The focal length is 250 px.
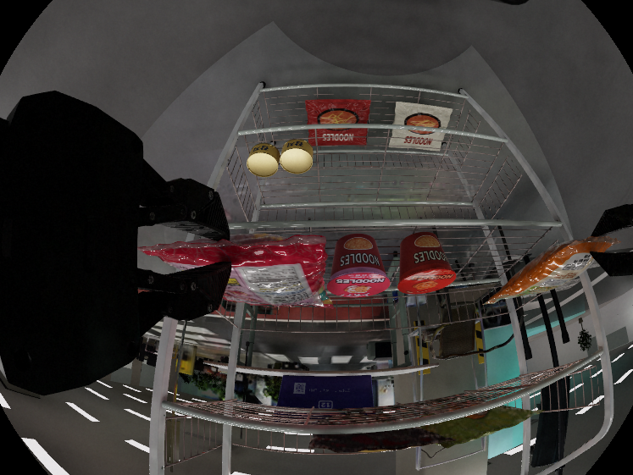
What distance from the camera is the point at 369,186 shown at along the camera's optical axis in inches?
42.54

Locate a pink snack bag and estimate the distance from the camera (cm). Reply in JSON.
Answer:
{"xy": [291, 281], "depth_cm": 21.6}

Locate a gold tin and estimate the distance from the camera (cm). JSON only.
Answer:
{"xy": [295, 155], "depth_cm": 52.3}

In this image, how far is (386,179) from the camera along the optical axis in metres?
1.040

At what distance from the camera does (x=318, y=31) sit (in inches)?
21.41

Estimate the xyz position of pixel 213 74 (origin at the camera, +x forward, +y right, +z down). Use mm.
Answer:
(642, -343, -544)

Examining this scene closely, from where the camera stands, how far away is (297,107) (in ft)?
2.518

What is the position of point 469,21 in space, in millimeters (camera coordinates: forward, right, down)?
(437, 468, -663)

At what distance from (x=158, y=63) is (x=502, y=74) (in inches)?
47.07

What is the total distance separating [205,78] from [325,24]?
1.405 ft

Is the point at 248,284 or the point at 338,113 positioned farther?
the point at 338,113

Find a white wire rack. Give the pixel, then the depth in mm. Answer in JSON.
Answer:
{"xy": [155, 451], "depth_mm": 166}

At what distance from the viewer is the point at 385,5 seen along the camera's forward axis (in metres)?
0.456

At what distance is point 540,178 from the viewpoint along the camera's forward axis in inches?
35.74

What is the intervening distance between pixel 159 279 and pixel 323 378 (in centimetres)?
130.6

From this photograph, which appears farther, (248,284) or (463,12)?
(463,12)

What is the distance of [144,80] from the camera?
612 millimetres

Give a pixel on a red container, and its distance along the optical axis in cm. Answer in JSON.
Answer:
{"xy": [353, 278], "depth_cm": 32.7}

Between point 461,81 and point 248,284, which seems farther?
point 461,81

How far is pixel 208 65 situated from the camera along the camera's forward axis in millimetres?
614

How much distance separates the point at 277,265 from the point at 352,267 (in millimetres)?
156
